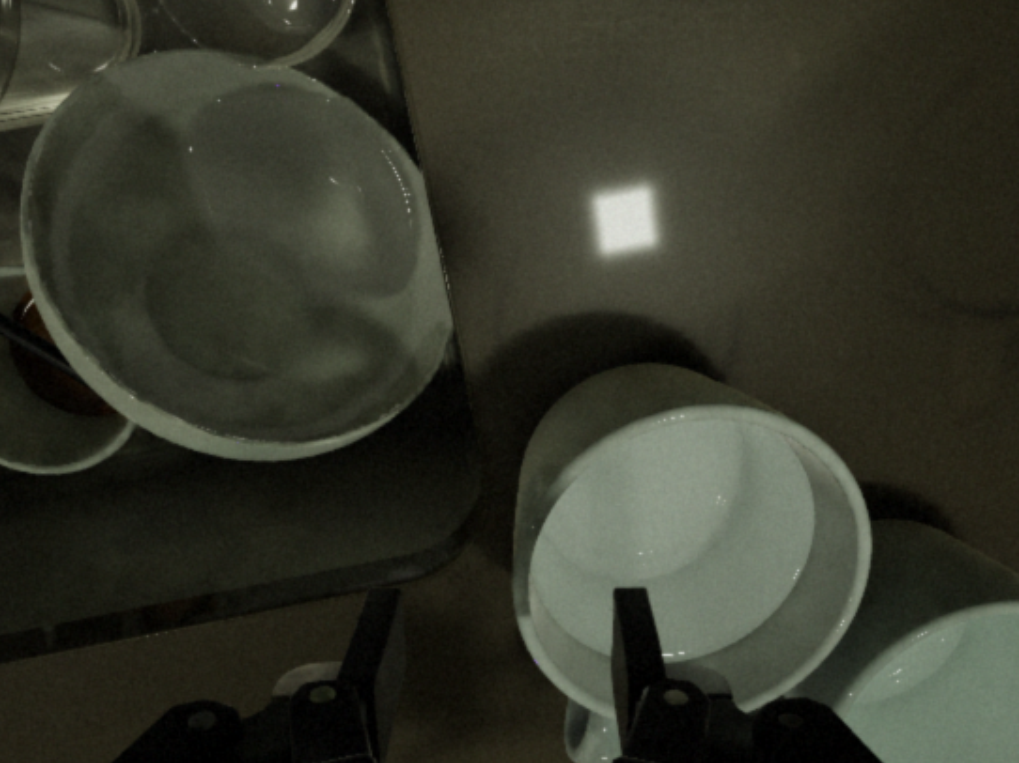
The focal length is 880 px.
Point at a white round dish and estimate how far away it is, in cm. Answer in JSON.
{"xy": [258, 202], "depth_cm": 38.6}
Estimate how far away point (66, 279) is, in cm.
33.7
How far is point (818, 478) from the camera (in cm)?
22.7
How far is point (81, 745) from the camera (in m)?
0.302
